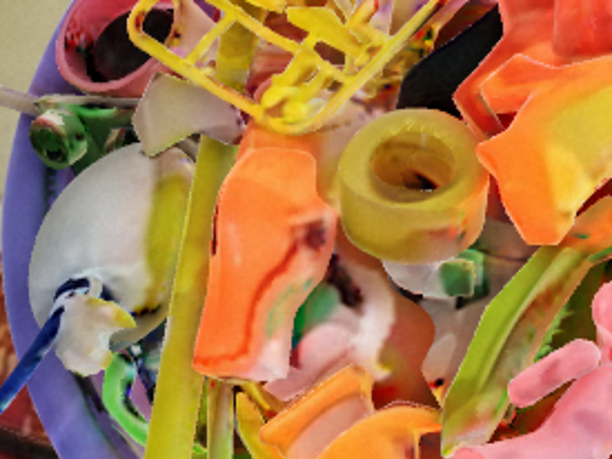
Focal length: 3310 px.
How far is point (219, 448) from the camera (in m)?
1.100
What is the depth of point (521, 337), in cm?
104.8
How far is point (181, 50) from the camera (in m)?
1.145
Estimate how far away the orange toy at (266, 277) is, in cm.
109.9
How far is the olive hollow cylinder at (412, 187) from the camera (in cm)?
106.6
